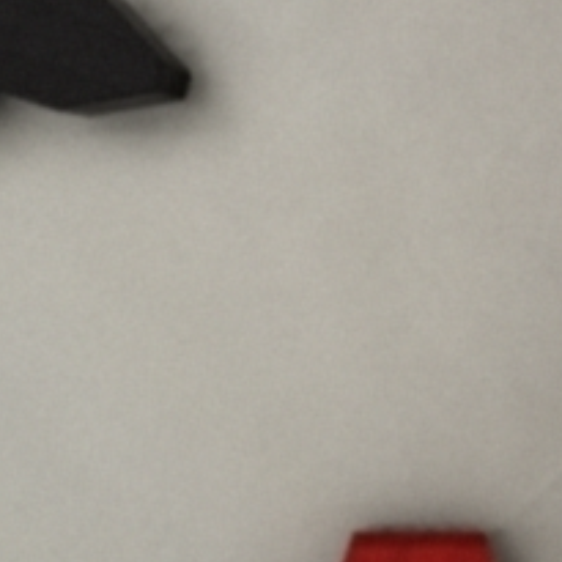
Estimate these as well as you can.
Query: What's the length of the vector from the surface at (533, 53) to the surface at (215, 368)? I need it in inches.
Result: 2 inches
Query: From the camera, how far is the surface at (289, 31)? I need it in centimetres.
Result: 7 centimetres
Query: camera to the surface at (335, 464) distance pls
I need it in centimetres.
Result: 8 centimetres
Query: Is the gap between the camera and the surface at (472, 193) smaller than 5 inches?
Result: yes
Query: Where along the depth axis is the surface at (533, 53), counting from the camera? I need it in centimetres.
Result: 7 centimetres
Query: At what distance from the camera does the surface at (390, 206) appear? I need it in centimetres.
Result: 7 centimetres
